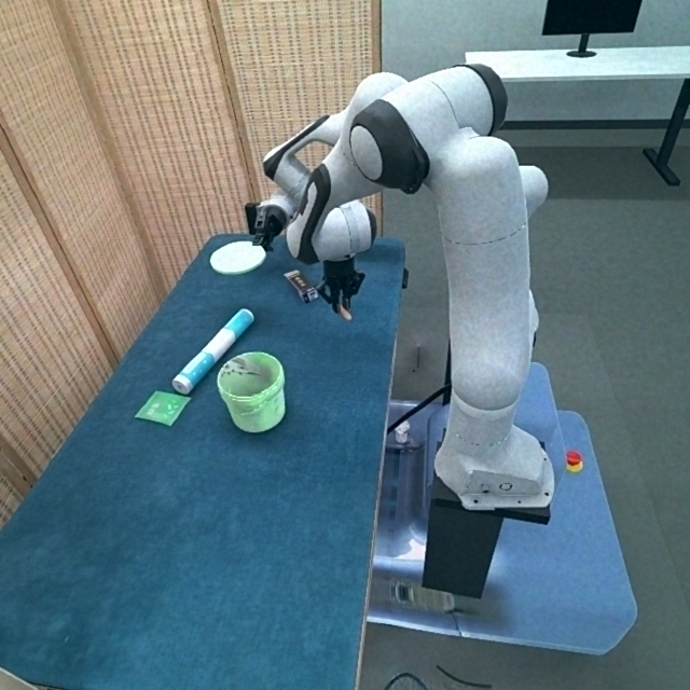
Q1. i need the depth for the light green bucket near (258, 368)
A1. Looks like 115.6cm.

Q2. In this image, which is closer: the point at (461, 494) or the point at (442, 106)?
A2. Closer: the point at (442, 106)

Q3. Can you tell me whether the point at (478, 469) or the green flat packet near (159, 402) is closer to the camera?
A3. That would be the point at (478, 469).

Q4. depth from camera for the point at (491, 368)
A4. About 66.9cm from the camera.

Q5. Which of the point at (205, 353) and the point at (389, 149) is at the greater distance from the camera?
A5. The point at (205, 353) is further.

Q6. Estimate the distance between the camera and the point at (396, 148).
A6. Depth: 59.0cm.

